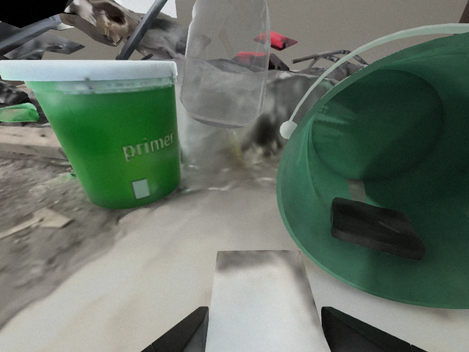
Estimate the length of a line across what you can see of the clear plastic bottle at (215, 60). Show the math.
True size ≈ 12.2 cm
Endpoints: (184, 57), (268, 66)
Size in the image = √((268 - 184)² + (66 - 57)²) = 84 px
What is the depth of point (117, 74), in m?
0.230
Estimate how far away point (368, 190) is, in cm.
29.6
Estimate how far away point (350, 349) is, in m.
0.070
